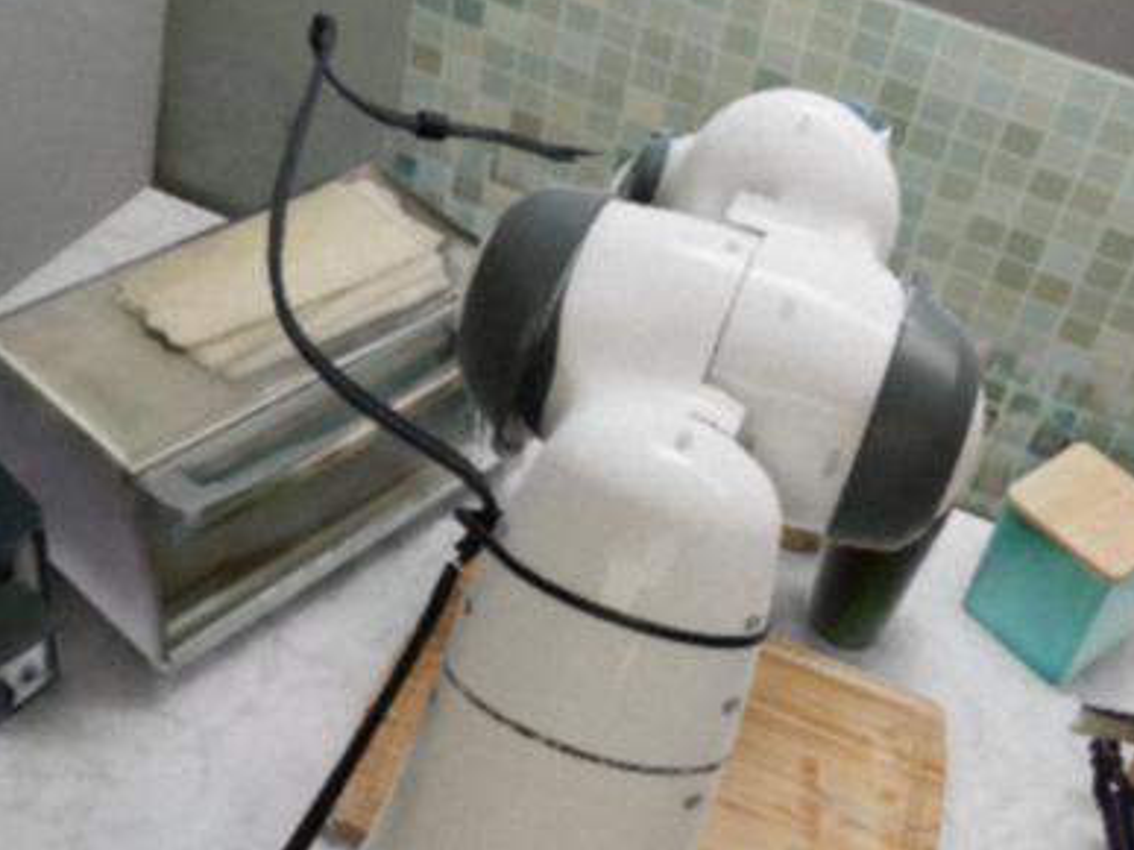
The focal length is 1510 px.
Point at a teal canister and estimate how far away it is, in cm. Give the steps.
Location: (1038, 596)
Edge pixels: (979, 557), (1130, 622)
Size in the image = √((1130 - 979)² + (622 - 557)²) = 164 px
Real size ≈ 15.0 cm
Depth = focal length · real size / size in the image = 1510 · 15.0 / 164 = 138.1 cm
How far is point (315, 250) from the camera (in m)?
1.207
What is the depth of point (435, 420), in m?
1.215
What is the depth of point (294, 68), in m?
1.440
